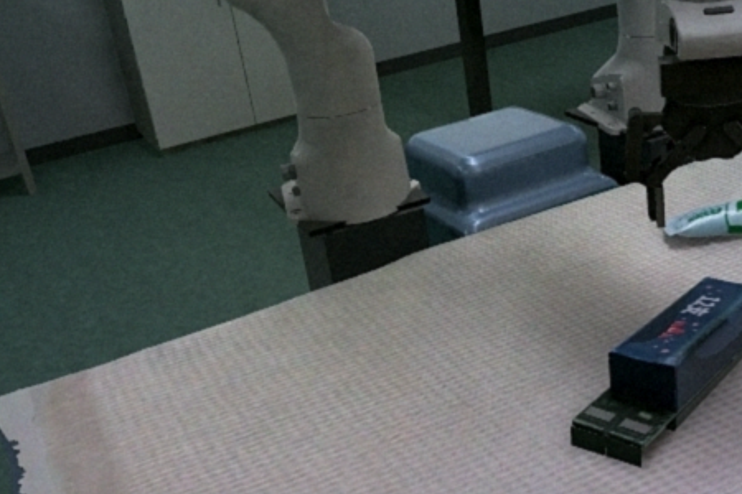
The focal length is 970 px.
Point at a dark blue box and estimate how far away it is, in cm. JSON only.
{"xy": [729, 316], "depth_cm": 78.9}
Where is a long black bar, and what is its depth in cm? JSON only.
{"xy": [596, 419], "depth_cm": 74.5}
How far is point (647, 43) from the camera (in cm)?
138.4
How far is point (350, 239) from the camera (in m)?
1.240
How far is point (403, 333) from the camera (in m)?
0.951
